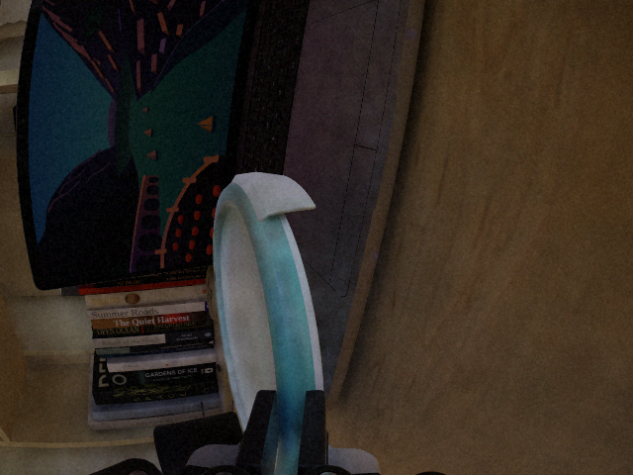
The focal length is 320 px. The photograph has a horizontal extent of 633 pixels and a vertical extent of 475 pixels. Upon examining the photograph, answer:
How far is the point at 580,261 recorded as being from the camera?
0.253 ft

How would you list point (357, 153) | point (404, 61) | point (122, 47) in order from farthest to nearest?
point (122, 47) → point (357, 153) → point (404, 61)

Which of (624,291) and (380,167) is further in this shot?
(380,167)

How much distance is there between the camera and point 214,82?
0.301 metres

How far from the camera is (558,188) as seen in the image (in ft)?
0.273

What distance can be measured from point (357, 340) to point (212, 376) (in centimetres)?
46.5

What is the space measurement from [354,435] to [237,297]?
0.412ft

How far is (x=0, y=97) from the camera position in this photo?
334mm

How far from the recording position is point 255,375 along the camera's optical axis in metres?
0.146

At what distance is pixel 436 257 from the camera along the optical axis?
0.435 ft

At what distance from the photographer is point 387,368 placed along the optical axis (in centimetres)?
16.2

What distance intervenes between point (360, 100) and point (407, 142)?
0.033 m

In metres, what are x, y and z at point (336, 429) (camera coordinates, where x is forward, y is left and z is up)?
(0.210, -0.015, -0.144)

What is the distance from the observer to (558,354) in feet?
0.269

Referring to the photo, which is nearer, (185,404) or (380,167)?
(380,167)

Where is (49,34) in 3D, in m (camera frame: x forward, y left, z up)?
(0.176, 0.241, 0.184)

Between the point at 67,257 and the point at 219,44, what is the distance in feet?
0.904
